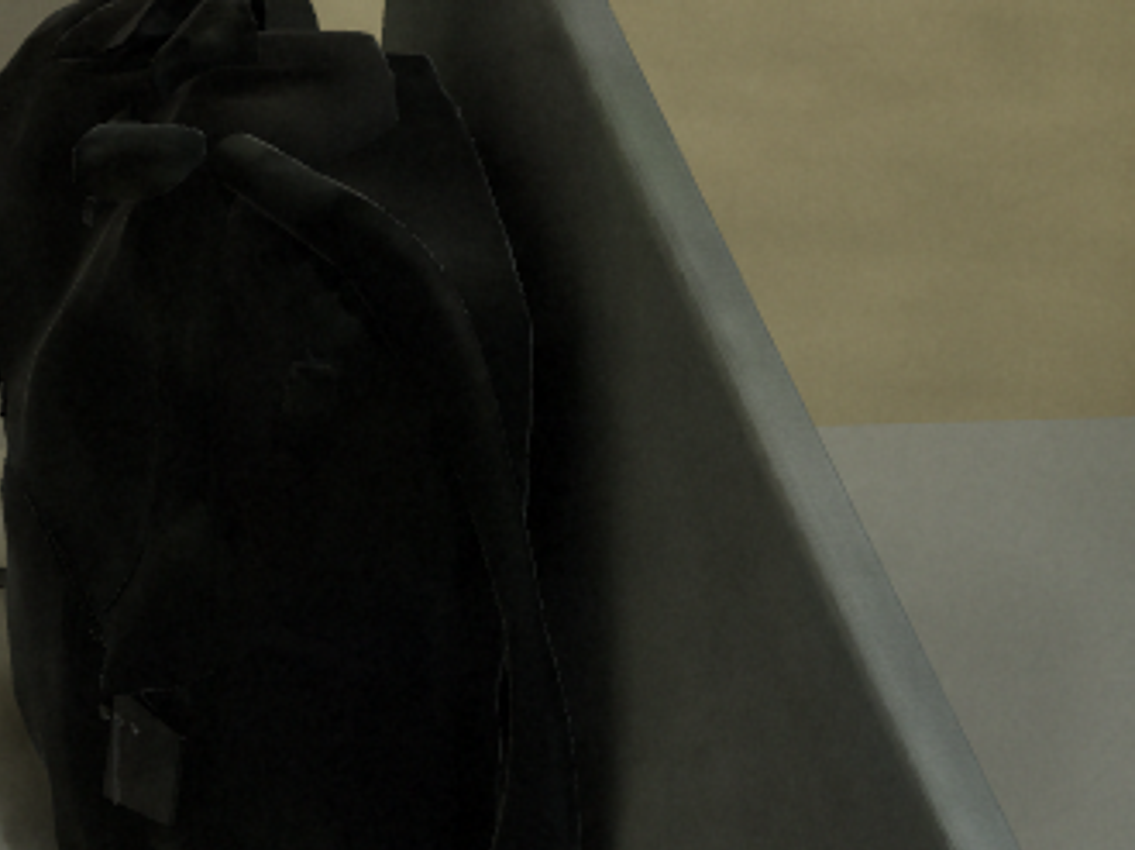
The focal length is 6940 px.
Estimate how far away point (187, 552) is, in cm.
286.8
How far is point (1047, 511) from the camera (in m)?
3.371
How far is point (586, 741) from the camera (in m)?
2.884
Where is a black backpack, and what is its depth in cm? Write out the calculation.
Pixel: (245, 724)
Edges: (51, 802), (498, 215)
Span in the image = sqrt((498 - 51)^2 + (802 - 215)^2) = 738 px
True span ≈ 33.4 cm
Distance = focal length * true span / span in the image = 6940 * 33.4 / 738 = 314.1 cm
